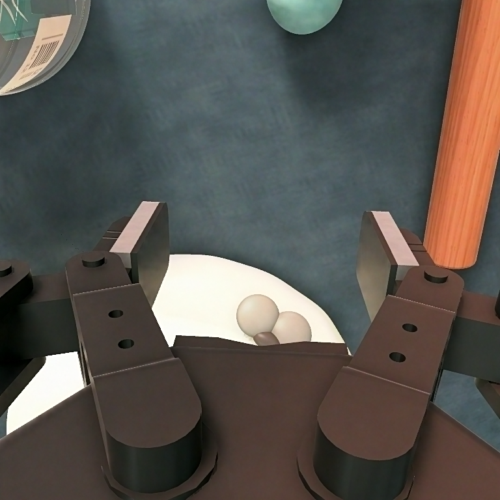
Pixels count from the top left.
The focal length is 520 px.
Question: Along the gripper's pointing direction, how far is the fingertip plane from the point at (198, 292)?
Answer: 7.6 cm

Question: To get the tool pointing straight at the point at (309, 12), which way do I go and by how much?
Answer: right by 1.6 cm, then up by 6.0 cm

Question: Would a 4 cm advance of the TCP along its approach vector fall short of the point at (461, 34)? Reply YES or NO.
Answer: YES

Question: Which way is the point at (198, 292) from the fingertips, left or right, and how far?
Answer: left by 3.2 cm

